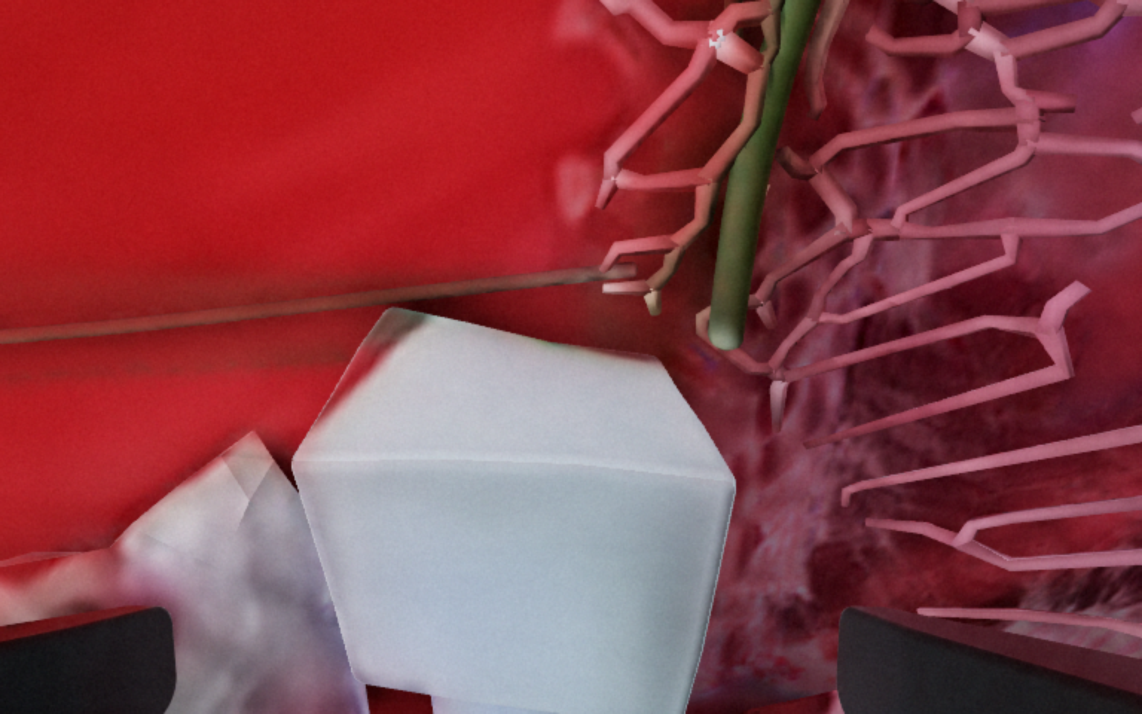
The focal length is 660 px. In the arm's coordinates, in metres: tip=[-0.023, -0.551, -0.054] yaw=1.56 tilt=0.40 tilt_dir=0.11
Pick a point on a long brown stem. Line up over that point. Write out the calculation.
Long brown stem: pixel (390, 296)
Spot straight below the gripper: (509, 570)
Error right in the image ≈ -0.020 m
Error up in the image ≈ 0.015 m
Image right, in the arm's axes = (cos(yaw), sin(yaw)) = (cos(1.56), sin(1.56)) = (0.011, 1.000)
Image up, in the arm's axes = (-sin(yaw), cos(yaw)) = (-1.000, 0.011)
Move = error right × image right + error up × image up = -0.020 × (0.011, 1.000) + 0.015 × (-1.000, 0.011) = (-0.015, -0.020) m
New position = tip + move = (-0.023, -0.551) + (-0.015, -0.020) = (-0.038, -0.571) m
Distance to move = √((-0.015)² + (-0.020)²) = 0.025 m
Lined up to begin with (within 0.02 m)? 0.025 ≥ 0.02, so no
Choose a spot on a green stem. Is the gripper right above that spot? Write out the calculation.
Green stem: pixel (736, 250)
Spot straight below the gripper: (509, 570)
Error right in the image ≈ 0.034 m
Error up in the image ≈ 0.027 m
Image right, in the arm's axes = (cos(yaw), sin(yaw)) = (cos(1.56), sin(1.56)) = (0.011, 1.000)
Image up, in the arm's axes = (-sin(yaw), cos(yaw)) = (-1.000, 0.011)
Move = error right × image right + error up × image up = 0.034 × (0.011, 1.000) + 0.027 × (-1.000, 0.011) = (-0.027, 0.034) m
New position = tip + move = (-0.023, -0.551) + (-0.027, 0.034) = (-0.050, -0.517) m
Distance to move = √((-0.027)² + 0.034²) = 0.043 m
Lined up (within 0.02 m)? 0.043 ≥ 0.02, so no
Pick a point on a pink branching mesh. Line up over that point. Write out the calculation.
Pink branching mesh: pixel (1031, 140)
Spot straight below the gripper: (509, 570)
Error right in the image ≈ 0.068 m
Error up in the image ≈ 0.044 m
Image right, in the arm's axes = (cos(yaw), sin(yaw)) = (cos(1.56), sin(1.56)) = (0.011, 1.000)
Image up, in the arm's axes = (-sin(yaw), cos(yaw)) = (-1.000, 0.011)
Move = error right × image right + error up × image up = 0.068 × (0.011, 1.000) + 0.044 × (-1.000, 0.011) = (-0.043, 0.068) m
New position = tip + move = (-0.023, -0.551) + (-0.043, 0.068) = (-0.066, -0.483) m
Distance to move = √((-0.043)² + 0.068²) = 0.080 m
Lined up to begin with (within 0.02 m)? 0.080 ≥ 0.02, so no
